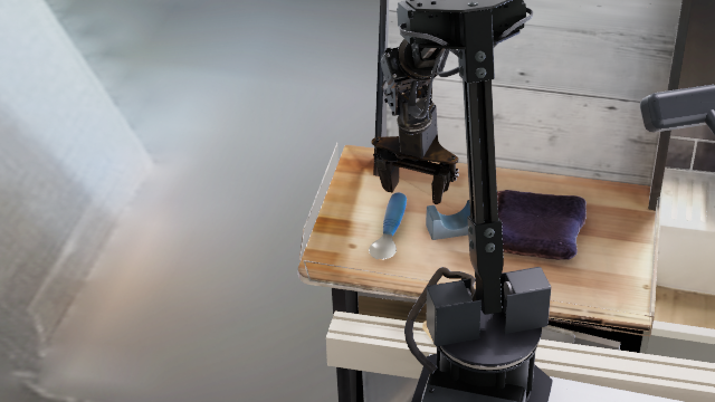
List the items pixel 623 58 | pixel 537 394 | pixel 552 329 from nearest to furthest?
pixel 537 394 < pixel 552 329 < pixel 623 58

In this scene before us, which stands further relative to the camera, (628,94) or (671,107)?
(628,94)

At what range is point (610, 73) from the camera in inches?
59.18

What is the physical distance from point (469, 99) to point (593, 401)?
0.33 metres

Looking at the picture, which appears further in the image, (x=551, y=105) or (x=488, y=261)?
(x=551, y=105)

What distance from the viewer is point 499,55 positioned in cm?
152.1

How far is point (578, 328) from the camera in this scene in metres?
1.46

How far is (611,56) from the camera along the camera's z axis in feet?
4.89

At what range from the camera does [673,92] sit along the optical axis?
973 mm

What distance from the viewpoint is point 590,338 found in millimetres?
1393

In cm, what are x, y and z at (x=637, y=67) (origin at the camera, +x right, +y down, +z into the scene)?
(32.4, -15.5, 149.1)

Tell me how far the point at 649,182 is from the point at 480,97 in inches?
22.17

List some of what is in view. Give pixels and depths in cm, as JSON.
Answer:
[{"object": "dark purple folded towel", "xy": [536, 230], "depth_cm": 148.3}, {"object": "spoon", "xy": [383, 251], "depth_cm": 147.5}]

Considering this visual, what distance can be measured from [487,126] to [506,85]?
1.527 ft

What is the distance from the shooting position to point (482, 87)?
1.08 meters

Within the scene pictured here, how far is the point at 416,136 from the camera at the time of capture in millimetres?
1404

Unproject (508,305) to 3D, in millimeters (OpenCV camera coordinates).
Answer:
(135, 93, 1148)

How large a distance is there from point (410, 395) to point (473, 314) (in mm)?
420
